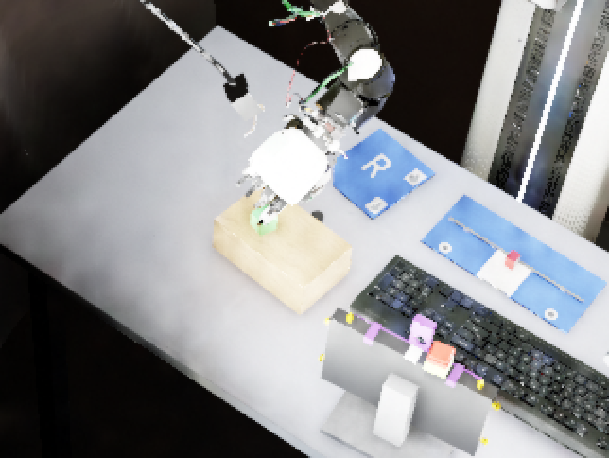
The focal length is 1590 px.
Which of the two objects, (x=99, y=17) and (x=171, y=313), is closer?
(x=171, y=313)

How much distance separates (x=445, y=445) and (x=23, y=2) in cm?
104.4

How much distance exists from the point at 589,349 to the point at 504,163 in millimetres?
482

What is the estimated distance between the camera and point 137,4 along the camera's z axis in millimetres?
2960

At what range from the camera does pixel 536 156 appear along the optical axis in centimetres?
273.6

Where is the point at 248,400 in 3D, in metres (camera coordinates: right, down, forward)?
(-0.080, 0.248, 2.333)

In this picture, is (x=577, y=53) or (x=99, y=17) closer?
(x=577, y=53)

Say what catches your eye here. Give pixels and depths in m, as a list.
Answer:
- blue rectangular panel [488,231]: 2.559 m
- grey metallic stand [398,419]: 2.240 m
- wooden block [295,279]: 2.387 m

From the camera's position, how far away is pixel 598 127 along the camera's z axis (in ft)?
8.550

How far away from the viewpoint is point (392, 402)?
221.8cm

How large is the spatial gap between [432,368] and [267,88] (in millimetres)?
753

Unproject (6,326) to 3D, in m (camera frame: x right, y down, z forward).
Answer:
(-0.586, 0.191, 3.197)

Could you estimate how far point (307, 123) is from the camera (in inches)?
87.35

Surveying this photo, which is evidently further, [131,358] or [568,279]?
[131,358]

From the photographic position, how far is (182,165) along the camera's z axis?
259.7cm

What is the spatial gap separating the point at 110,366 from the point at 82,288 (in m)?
0.829

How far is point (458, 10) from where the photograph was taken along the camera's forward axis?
3968 millimetres

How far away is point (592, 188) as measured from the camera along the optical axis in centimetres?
273.1
